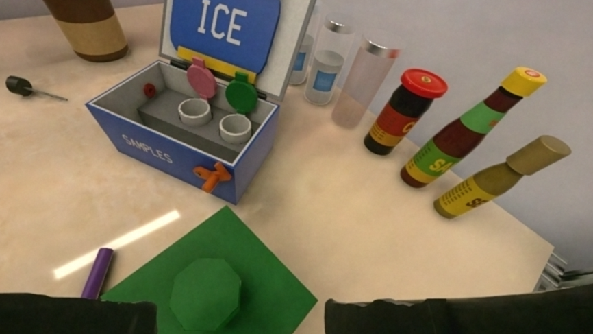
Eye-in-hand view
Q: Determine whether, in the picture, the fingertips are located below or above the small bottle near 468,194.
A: The fingertips appear below the small bottle near 468,194 in the picture.
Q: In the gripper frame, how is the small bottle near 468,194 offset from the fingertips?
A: Move the gripper 29.3cm right, 2.0cm down and 22.9cm forward.
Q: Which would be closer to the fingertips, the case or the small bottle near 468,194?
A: Nearer: the case
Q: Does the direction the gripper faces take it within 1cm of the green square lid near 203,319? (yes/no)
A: no
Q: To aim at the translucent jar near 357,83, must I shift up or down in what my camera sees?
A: It's up.
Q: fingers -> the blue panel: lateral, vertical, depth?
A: Looks like 5.9cm left, 21.0cm up and 28.1cm forward.
